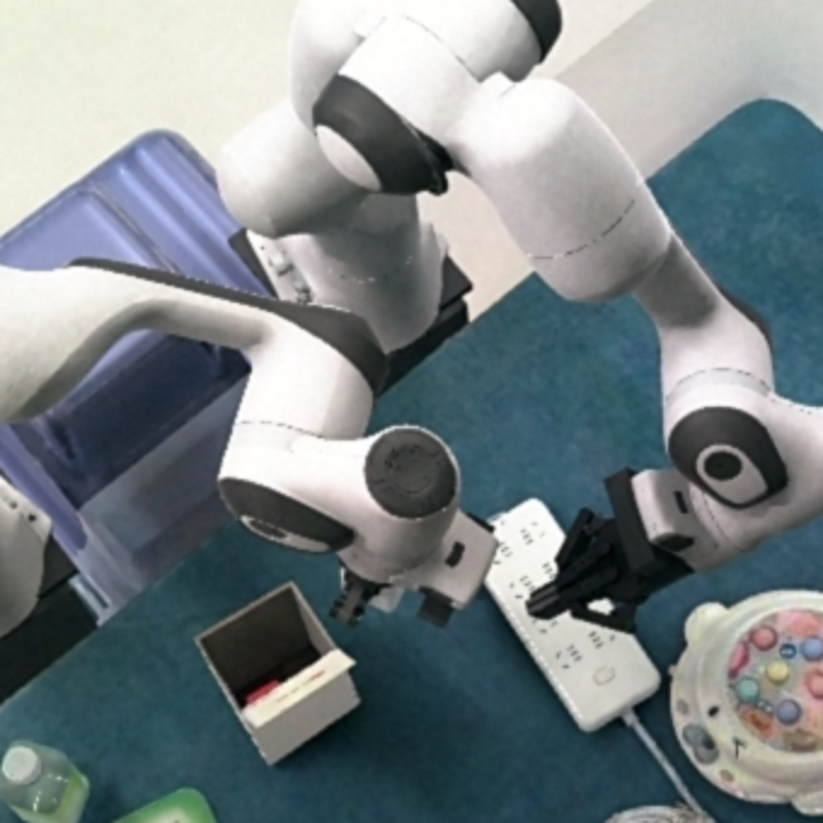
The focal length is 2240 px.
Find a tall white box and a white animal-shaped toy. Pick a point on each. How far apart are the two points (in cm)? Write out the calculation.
Tall white box: pixel (240, 640), depth ≈ 208.4 cm
White animal-shaped toy: pixel (739, 720), depth ≈ 215.4 cm
Offset across the image ≈ 47.6 cm
Depth offset = 215.4 - 208.4 = 7.0 cm
Straight-line distance = √(offset across the image² + depth offset²) = √(47.6² + 7.0²) = 48.1 cm
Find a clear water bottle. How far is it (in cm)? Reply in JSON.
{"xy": [49, 812], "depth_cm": 206.4}
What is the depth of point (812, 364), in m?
2.334
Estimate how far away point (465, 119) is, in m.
1.680
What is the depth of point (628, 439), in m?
2.302
